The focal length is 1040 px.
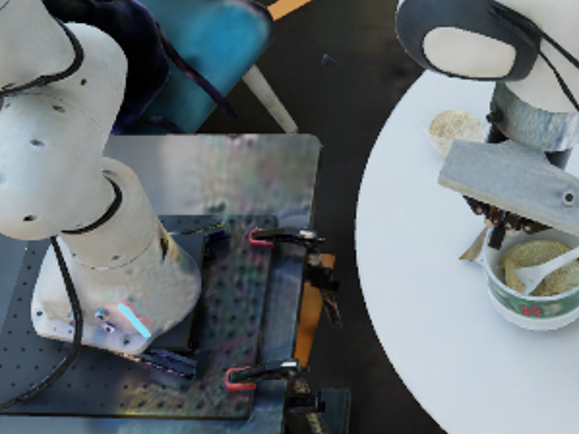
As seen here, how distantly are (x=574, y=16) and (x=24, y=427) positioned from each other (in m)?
0.91

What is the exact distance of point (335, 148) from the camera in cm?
265.6

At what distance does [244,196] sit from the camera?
149.2 cm

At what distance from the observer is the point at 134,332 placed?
1334 mm

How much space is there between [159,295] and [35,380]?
0.21 metres

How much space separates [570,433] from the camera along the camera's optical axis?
1027mm

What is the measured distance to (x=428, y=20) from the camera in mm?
774

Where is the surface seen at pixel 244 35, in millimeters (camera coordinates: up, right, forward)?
(406, -99, 2351)

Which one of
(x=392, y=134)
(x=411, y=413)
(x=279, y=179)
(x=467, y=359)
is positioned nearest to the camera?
(x=467, y=359)

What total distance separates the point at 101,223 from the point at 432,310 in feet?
1.24

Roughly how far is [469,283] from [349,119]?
159.0 centimetres

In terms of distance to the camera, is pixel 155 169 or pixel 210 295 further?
pixel 155 169

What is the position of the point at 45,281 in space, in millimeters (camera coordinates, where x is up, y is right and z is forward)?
(-82, -307, 1329)

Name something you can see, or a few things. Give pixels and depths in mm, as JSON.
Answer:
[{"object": "white plastic spoon", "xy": [545, 268], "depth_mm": 1075}]

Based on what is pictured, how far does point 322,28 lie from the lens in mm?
2912

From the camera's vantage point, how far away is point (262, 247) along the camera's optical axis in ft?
4.66

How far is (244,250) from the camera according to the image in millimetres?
1423

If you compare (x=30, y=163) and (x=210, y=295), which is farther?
(x=210, y=295)
